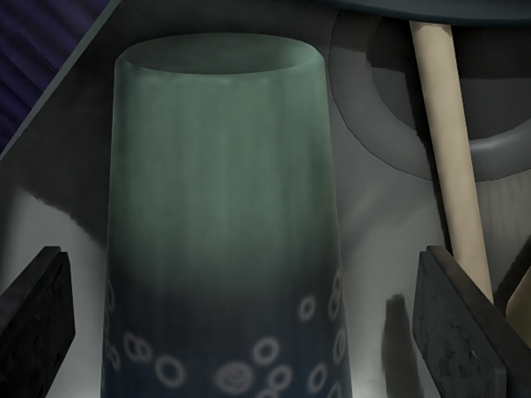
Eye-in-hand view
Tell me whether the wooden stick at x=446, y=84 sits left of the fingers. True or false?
false
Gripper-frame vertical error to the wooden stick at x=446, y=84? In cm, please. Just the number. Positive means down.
-4.6
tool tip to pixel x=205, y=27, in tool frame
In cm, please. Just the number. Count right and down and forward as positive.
(-1.2, -6.1, 5.1)
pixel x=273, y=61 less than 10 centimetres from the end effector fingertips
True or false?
true
